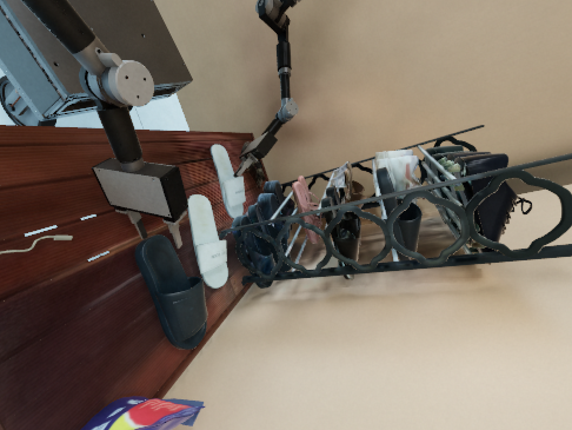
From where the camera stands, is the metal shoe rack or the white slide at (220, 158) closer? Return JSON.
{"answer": "metal shoe rack"}
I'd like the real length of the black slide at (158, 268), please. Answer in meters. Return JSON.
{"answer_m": 0.278}
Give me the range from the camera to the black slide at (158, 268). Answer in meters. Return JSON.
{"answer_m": 0.526}
